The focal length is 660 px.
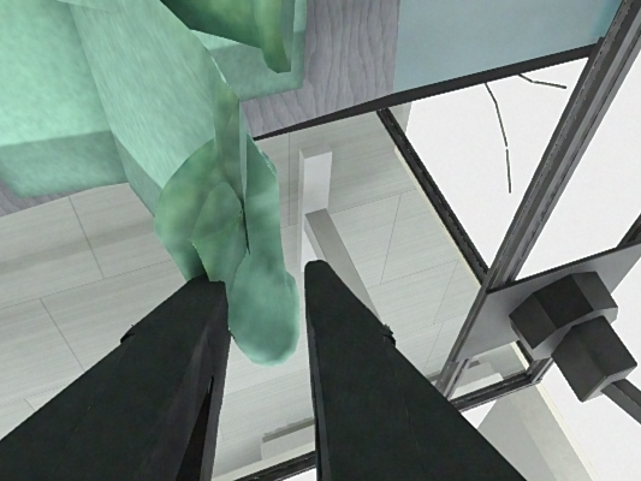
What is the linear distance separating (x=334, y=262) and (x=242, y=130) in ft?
5.06

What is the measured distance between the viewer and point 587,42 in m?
0.43

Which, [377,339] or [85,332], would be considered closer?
[377,339]

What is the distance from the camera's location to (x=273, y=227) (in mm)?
121

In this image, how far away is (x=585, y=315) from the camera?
65.9 centimetres

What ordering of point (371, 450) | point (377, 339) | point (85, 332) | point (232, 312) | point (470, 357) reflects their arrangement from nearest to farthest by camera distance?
point (371, 450), point (377, 339), point (232, 312), point (470, 357), point (85, 332)

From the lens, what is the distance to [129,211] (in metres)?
1.51

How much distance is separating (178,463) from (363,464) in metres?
0.03

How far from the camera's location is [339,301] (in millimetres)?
105

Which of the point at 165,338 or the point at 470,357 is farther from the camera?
the point at 470,357

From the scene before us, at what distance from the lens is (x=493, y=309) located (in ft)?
2.23

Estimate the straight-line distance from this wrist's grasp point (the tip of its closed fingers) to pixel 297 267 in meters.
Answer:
1.87

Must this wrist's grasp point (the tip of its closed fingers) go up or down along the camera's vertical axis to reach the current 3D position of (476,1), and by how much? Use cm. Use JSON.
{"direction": "up", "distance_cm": 13.6}

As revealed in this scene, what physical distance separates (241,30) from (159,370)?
0.181 feet

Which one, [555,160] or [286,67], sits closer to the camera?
[286,67]

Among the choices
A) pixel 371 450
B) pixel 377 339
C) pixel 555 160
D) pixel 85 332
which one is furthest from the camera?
pixel 85 332

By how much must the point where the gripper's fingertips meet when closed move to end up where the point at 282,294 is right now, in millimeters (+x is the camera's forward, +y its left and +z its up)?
(8, -2, -5)

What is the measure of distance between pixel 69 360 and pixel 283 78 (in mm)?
1901

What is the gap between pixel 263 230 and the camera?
0.12 m

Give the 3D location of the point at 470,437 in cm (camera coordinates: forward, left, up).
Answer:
(7.3, -1.6, -2.2)

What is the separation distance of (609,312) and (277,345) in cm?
63.1

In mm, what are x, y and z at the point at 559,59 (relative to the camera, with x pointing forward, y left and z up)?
(434, -155, 118)

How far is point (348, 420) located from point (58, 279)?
1667 millimetres

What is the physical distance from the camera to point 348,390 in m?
0.08

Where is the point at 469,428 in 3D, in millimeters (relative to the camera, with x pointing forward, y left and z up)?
(74, -17, -21)

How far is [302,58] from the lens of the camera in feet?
0.69

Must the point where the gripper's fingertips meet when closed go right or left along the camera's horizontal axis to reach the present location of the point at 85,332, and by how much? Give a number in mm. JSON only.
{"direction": "left", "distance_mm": 648}
